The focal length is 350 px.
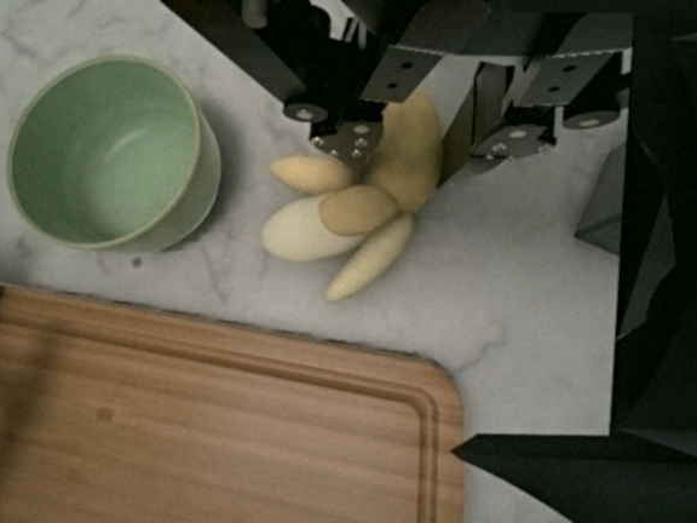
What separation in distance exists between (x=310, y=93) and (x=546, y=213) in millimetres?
181

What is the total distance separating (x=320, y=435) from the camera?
0.19 meters

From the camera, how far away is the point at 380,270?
0.19 metres

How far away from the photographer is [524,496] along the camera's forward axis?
19.5 centimetres

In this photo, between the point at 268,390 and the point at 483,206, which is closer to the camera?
the point at 268,390

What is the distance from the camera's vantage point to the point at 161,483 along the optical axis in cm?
18.9

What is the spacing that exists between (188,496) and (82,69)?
0.829ft

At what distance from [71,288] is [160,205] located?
0.08m

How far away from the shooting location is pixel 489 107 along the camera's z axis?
124 mm

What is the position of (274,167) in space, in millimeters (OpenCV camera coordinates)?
(-45, -56, 204)

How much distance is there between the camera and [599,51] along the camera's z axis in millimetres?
67

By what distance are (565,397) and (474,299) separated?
2.80 inches

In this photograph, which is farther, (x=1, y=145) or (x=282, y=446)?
(x=1, y=145)

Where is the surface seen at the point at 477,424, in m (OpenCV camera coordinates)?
(0.072, 0.093, 0.202)

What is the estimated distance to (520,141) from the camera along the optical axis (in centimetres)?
12.2

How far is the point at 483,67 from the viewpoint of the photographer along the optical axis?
13.1 cm

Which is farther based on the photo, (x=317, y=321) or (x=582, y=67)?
(x=317, y=321)
